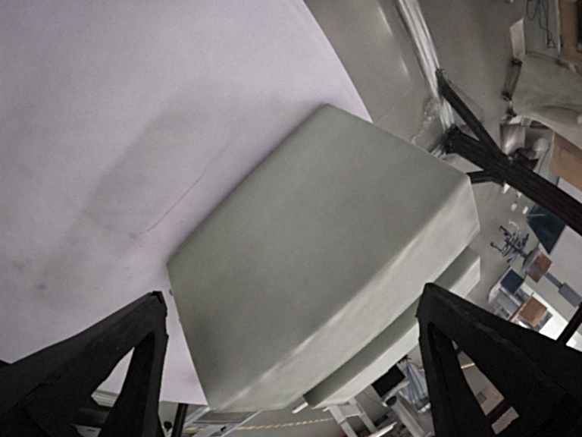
Along the gripper's pointing direction, would the grey-green box at 311,283 lie beyond a 0.04 meters advance?
Answer: Yes.
Left or right of the gripper: the grey-green box at 311,283?
Answer: Right.
Is the spot at pixel 402,303 less than 0.06 meters from the gripper's fingertips?
Answer: No.
